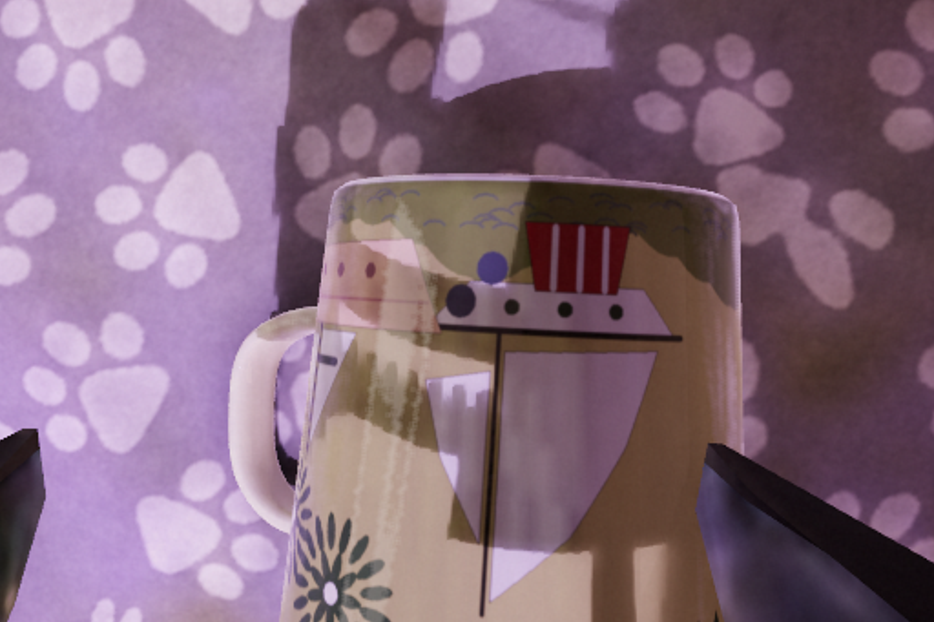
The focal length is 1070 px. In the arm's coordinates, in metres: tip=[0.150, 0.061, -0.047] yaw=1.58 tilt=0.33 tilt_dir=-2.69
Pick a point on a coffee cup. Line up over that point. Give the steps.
Coffee cup: pixel (495, 515)
Spot straight below the gripper: (398, 415)
Gap right in the picture ~ 0.016 m
Gap up in the picture ~ -0.014 m
Picture right, in the arm's axes = (cos(yaw), sin(yaw)) = (cos(1.58), sin(1.58)) = (-0.009, 1.000)
Picture up, in the arm's axes = (-sin(yaw), cos(yaw)) = (-1.000, -0.009)
Move = gap right * picture right + gap up * picture up = 0.016 * (-0.009, 1.000) + (-0.014) * (-1.000, -0.009) = (0.014, 0.016) m
New position = tip + move = (0.150, 0.061) + (0.014, 0.016) = (0.164, 0.077) m
Length of the move = sqrt(0.014**2 + 0.016**2) = 0.021 m
Lined up already (within 0.02 m)? 0.021 >= 0.02, so no
